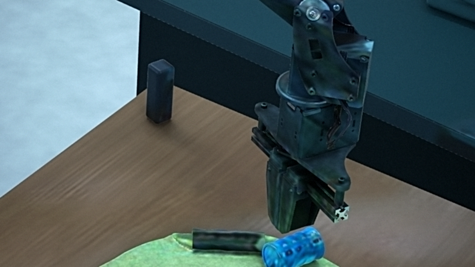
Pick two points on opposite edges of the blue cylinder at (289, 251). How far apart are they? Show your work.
True span: about 4.1 cm
Opposite edges: (263, 262), (322, 239)
Span in the image = sqrt((322 - 263)^2 + (262 - 239)^2) = 63 px
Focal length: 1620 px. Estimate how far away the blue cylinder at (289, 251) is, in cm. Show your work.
Depth = focal length * true span / span in the image = 1620 * 4.1 / 63 = 105.4 cm
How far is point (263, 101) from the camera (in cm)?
139.3
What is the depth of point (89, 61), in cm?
265.1
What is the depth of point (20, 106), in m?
2.527
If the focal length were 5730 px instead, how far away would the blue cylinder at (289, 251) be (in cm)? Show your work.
Depth = focal length * true span / span in the image = 5730 * 4.1 / 63 = 372.9 cm
